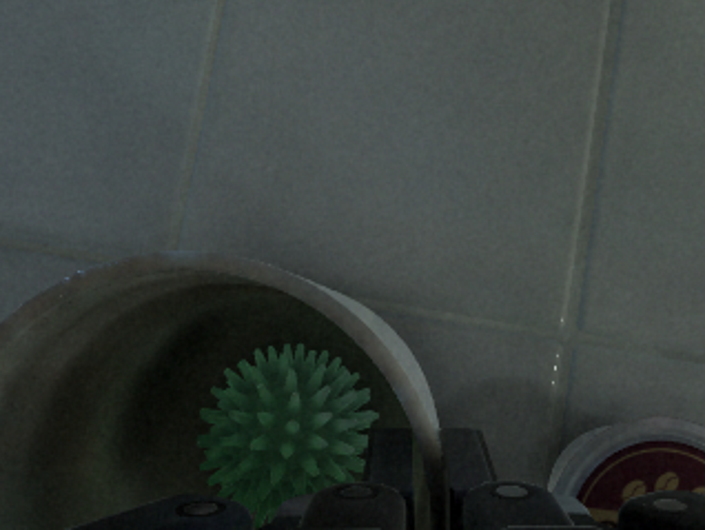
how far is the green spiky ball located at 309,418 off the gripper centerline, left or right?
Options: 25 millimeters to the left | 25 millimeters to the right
25 millimeters to the left

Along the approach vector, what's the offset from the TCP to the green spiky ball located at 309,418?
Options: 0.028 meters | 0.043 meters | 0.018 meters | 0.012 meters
0.043 meters

